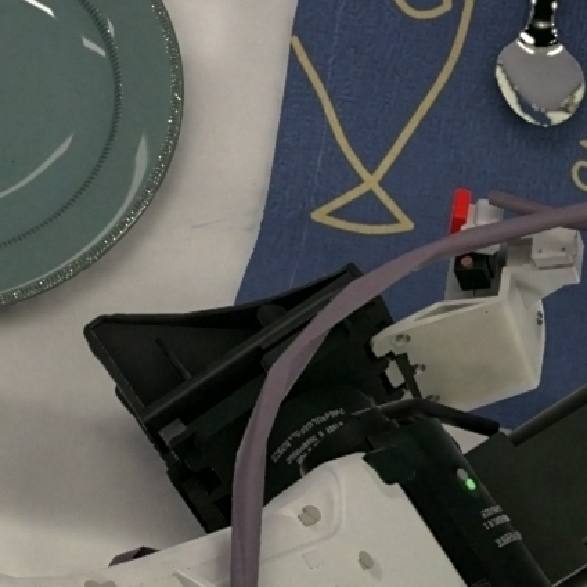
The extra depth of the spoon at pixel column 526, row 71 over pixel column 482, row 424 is 25.9 cm.
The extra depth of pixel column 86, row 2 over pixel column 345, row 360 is 19.3 cm.
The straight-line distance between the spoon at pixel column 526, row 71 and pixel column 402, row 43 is 6.2 cm.
